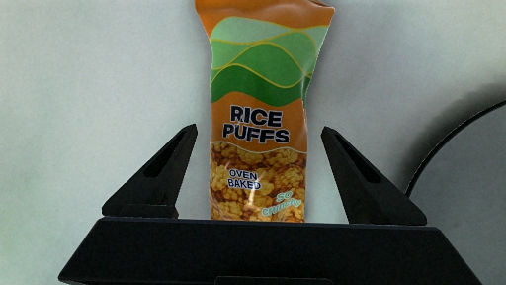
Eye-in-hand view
the spot at pixel (283, 67) L/R of the jaws:
right
the spot at pixel (165, 19) side relative to gripper (left/right):
left
forward gap from the gripper tips along the approach axis to the spot at pixel (165, 19) (mm):
84
TCP to the spot at pixel (283, 67) along tool axis (mm):
17
the spot at pixel (129, 128) horizontal offset from tool tip (mm; use signs: + is right):
-128
the spot at pixel (129, 128) forward distance from tips along the approach axis (mm):
34
